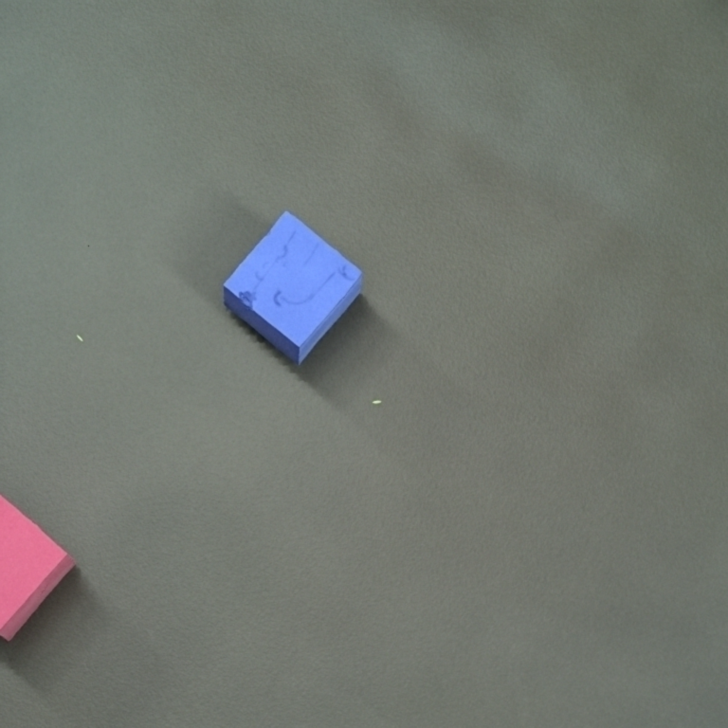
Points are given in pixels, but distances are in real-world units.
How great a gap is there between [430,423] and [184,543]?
16.4 centimetres

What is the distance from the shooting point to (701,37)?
155.7cm

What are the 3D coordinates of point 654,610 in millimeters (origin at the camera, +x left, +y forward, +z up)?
(-173, 1495, -147)

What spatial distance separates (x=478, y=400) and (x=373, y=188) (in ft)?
0.478

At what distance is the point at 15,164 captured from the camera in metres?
1.528

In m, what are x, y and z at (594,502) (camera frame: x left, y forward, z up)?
(-0.138, 1.505, -0.083)

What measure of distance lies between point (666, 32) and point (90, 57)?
357 mm

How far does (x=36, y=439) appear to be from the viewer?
149.9 cm

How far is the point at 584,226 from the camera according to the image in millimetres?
1536

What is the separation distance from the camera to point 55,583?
1474 millimetres

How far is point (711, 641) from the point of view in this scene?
4.900 feet

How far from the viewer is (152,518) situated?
1.494 m

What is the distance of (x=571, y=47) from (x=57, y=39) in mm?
317

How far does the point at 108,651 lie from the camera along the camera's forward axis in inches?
58.23
